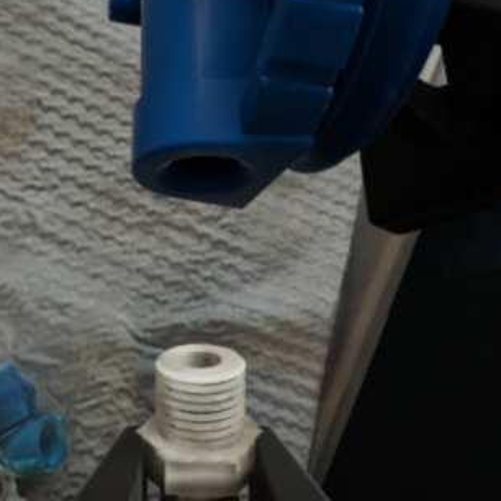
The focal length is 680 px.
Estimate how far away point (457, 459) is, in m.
1.491
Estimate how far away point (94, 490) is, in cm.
8.3
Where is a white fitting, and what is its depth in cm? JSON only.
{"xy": [200, 433], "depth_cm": 9.6}
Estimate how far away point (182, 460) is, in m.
0.094
